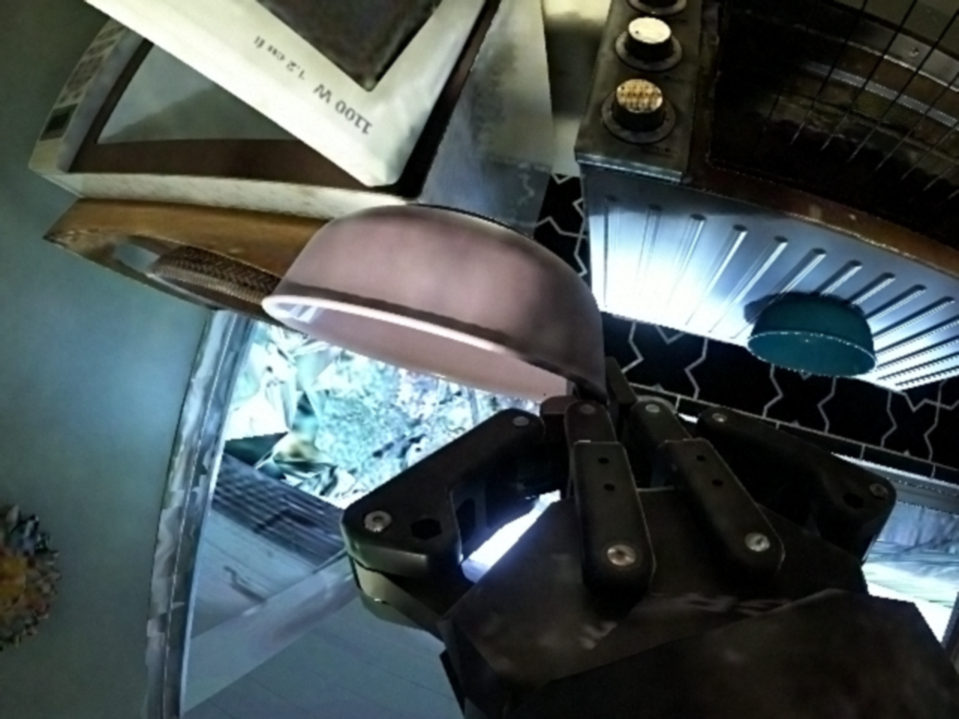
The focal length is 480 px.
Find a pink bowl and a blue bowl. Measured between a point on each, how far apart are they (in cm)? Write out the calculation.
Pink bowl: pixel (403, 268), depth ≈ 10.8 cm
Blue bowl: pixel (841, 333), depth ≈ 27.6 cm
Difference across the image ≈ 27.3 cm
Depth difference = 27.6 - 10.8 = 16.8 cm
Straight-line distance = sqrt(difference across the image^2 + depth difference^2) = sqrt(27.3^2 + 16.8^2) = 32.1 cm
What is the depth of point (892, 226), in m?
0.211
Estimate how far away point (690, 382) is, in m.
0.633
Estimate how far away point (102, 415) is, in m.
0.657
